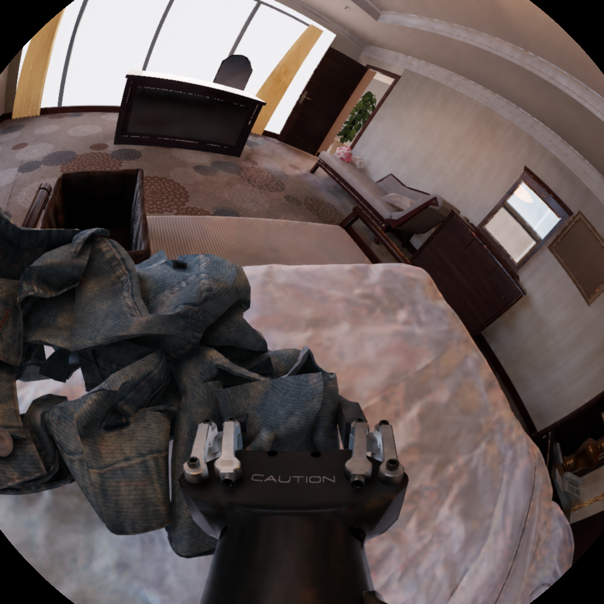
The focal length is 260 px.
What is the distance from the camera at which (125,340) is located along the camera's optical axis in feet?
0.53

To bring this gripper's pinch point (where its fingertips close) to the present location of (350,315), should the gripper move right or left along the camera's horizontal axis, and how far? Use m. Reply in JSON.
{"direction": "right", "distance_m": 0.145}

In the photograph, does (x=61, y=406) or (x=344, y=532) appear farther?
(x=61, y=406)

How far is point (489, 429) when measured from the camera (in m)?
0.75

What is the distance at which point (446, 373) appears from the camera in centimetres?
79.0

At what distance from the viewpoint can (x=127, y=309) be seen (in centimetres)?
14.9

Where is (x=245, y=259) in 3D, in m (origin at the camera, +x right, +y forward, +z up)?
(-0.212, 0.944, 0.157)

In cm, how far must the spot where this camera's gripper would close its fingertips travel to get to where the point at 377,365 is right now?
49.2

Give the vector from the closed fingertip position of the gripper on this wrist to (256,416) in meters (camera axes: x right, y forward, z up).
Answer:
(-0.024, -0.052, 0.005)

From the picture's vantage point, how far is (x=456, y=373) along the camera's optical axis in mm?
826

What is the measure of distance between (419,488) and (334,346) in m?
0.41

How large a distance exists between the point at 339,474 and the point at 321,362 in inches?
18.98

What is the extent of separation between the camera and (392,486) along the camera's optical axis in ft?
0.25

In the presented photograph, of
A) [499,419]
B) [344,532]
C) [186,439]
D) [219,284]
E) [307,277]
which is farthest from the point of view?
[499,419]

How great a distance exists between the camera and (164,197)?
5.433 feet

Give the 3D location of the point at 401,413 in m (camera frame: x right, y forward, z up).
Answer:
(0.257, 0.594, -0.285)

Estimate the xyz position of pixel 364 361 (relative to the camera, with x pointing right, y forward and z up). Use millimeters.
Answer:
(156, 631, -149)

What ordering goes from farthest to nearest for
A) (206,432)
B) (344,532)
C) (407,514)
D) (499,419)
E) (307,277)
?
(499,419), (307,277), (407,514), (206,432), (344,532)

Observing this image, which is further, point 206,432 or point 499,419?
point 499,419

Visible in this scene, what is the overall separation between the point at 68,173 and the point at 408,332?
1.21 m

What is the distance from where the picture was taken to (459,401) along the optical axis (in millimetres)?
730

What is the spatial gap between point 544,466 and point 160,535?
1554mm

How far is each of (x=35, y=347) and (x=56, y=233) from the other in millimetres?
104

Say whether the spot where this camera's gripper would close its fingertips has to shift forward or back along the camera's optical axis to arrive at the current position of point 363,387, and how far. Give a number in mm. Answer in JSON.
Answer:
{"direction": "forward", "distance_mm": 378}

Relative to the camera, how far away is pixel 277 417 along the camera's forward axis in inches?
5.81

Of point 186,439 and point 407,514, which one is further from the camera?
point 407,514

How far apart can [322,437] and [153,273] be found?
0.607 ft
